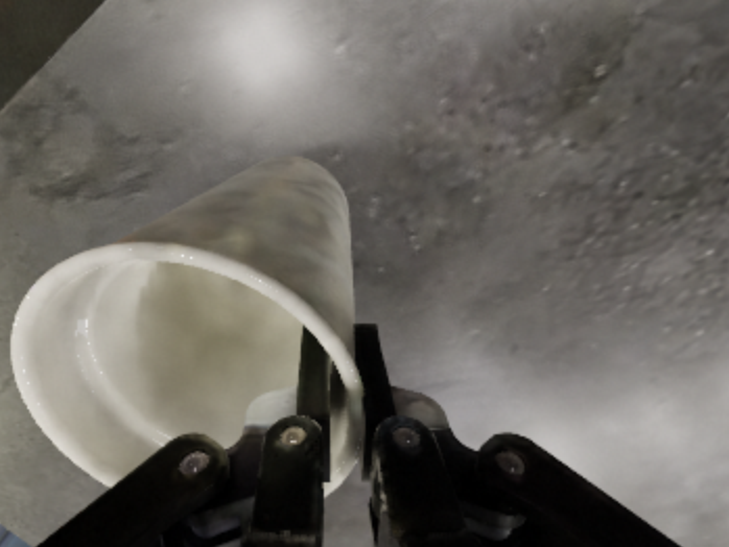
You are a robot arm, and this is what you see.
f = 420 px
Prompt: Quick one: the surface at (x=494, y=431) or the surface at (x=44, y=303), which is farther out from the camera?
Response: the surface at (x=494, y=431)

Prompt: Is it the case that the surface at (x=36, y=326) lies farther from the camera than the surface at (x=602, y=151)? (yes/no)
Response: no

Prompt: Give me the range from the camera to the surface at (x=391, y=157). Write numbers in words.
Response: two hundred fifty-two millimetres

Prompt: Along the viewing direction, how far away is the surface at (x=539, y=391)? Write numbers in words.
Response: three hundred twenty-seven millimetres

